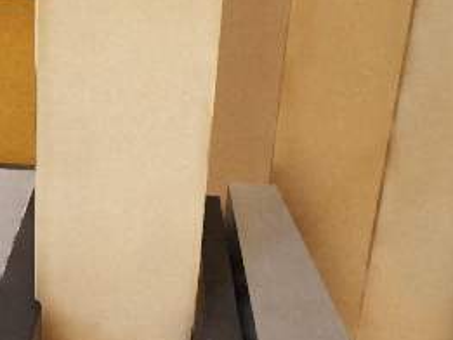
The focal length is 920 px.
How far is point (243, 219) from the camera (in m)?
0.071
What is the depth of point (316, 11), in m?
0.079
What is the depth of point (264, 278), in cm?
6.2
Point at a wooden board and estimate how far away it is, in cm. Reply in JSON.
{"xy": [434, 169], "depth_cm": 8.4}
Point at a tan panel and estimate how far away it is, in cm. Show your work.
Pixel: (94, 203)
Endpoints: (34, 295), (195, 297)
Size in pixels = sqrt((195 - 34)^2 + (297 - 295)^2) = 161 px
Actual size ≈ 1.0 cm
Distance from the camera = focal length * actual size / size in pixels = 920 * 1.0 / 161 = 5.7 cm
